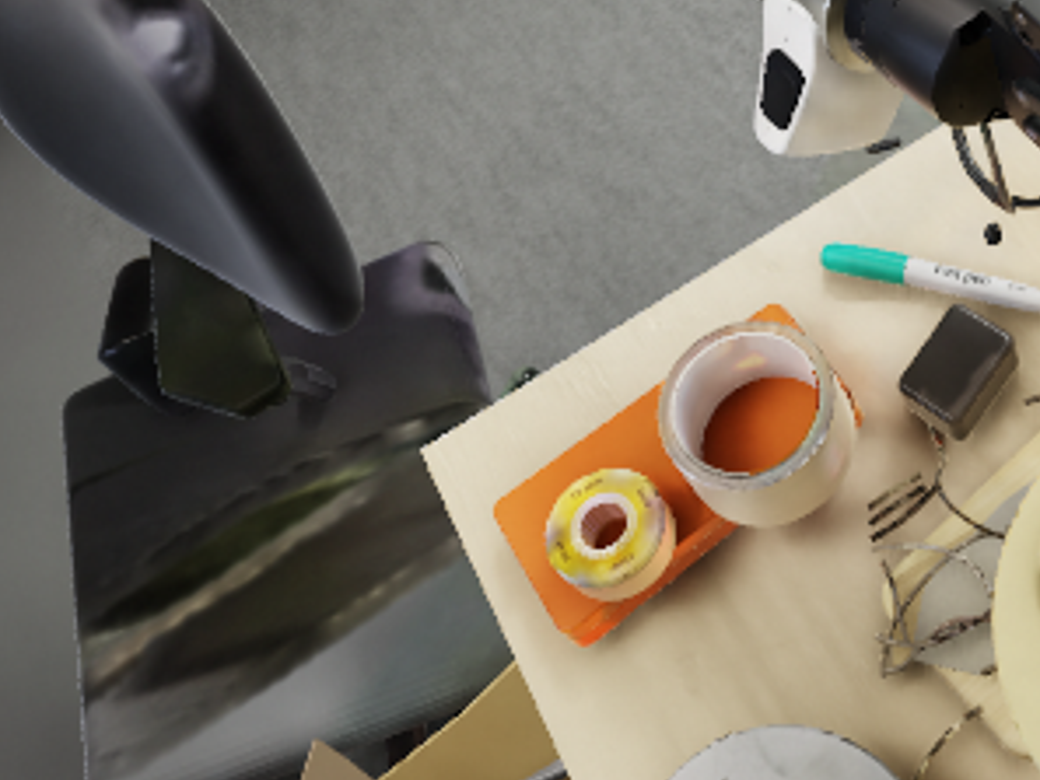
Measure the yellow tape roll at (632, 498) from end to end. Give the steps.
True span ≈ 6.6 cm
Edges: (567, 580), (658, 489)
Span in the image = sqrt((658 - 567)^2 + (580 - 489)^2) = 129 px
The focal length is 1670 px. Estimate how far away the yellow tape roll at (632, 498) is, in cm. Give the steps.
Distance = focal length * true span / span in the image = 1670 * 6.6 / 129 = 85.4 cm
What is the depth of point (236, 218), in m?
1.241
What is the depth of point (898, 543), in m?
0.850
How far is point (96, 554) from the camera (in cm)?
163.4
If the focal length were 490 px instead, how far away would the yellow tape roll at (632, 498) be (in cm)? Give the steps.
Distance = focal length * true span / span in the image = 490 * 6.6 / 129 = 25.1 cm
